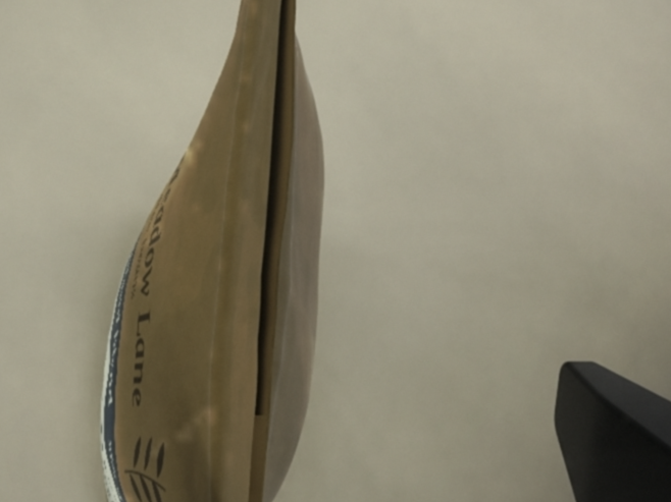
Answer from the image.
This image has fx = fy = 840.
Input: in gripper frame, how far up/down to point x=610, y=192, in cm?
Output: 3.9 cm down
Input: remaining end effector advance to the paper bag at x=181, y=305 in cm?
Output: roughly 4.5 cm
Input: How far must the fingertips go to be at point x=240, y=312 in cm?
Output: roughly 1.2 cm
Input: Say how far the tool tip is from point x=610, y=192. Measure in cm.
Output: roughly 25.0 cm
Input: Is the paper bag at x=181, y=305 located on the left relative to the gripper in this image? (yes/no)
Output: yes
